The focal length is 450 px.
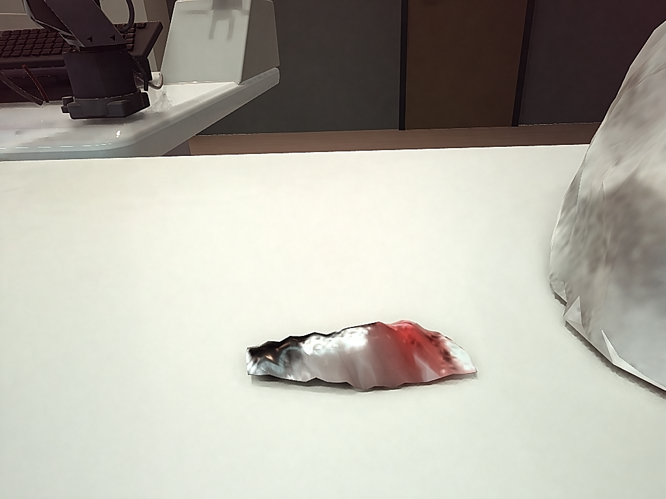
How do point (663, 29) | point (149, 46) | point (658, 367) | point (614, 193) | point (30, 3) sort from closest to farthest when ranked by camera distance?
point (658, 367) → point (614, 193) → point (663, 29) → point (30, 3) → point (149, 46)

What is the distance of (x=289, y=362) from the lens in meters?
0.115

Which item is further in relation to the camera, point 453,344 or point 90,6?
point 90,6

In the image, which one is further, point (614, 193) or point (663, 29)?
point (663, 29)

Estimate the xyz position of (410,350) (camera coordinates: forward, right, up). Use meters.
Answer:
(0.117, 0.020, -0.026)

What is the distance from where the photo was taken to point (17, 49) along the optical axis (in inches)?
31.98

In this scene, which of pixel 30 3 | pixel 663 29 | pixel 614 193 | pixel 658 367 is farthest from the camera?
pixel 30 3

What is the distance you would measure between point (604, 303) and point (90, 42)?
46.5cm

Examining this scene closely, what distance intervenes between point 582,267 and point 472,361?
51mm

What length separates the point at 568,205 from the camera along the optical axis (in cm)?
16.2

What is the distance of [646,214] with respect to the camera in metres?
0.119

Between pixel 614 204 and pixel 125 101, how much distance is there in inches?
18.12

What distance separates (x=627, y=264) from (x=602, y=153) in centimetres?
4.7

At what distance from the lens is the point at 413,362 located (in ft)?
0.379

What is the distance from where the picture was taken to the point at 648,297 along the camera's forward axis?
11.3 cm

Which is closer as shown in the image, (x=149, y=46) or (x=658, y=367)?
(x=658, y=367)

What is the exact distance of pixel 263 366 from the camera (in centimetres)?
11.5

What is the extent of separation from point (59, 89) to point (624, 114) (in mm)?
712

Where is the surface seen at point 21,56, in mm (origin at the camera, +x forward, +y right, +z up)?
(807, -558, 346)

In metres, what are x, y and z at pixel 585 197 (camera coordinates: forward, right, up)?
(0.149, 0.083, 0.017)

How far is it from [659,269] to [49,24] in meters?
0.491

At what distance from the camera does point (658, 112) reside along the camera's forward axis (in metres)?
0.136

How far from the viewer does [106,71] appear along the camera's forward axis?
17.40 inches
